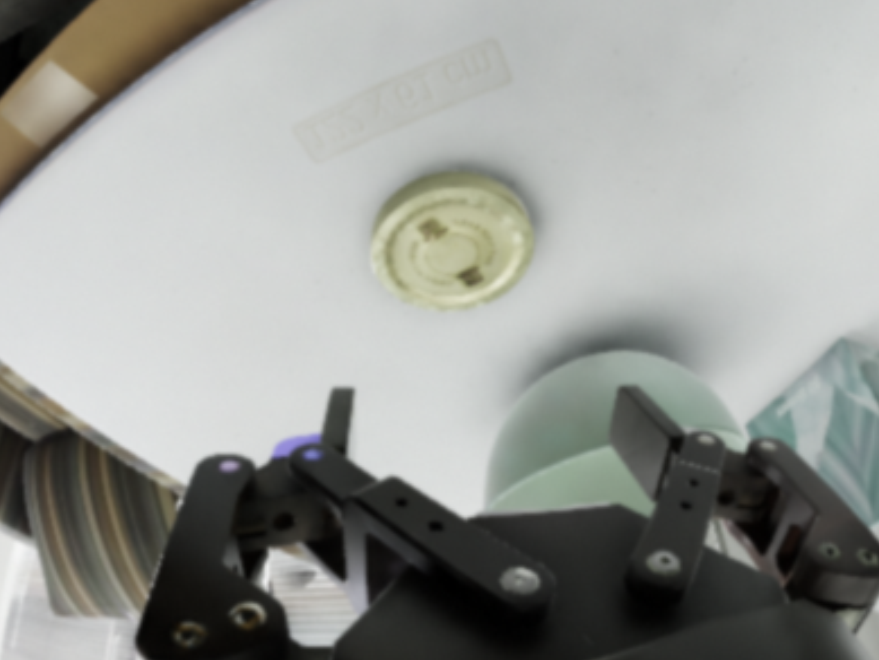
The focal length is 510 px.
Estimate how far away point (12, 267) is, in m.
0.208
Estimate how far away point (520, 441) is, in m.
0.224
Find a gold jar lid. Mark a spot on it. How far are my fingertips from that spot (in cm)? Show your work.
Where the fingertips would meet: at (483, 400), depth ~ 17.0 cm
Gold jar lid: at (412, 238), depth ~ 19.3 cm
Forward = object depth - fingertip depth = 19.3 - 17.0 = 2.3 cm
Right of the fingertips ~ -2.3 cm
Down from the fingertips ~ -5.9 cm
Distance = sqrt(forward**2 + right**2 + down**2) = sqrt(2.3**2 + (-2.3)**2 + (-5.9)**2) = 6.7 cm
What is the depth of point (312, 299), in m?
0.231
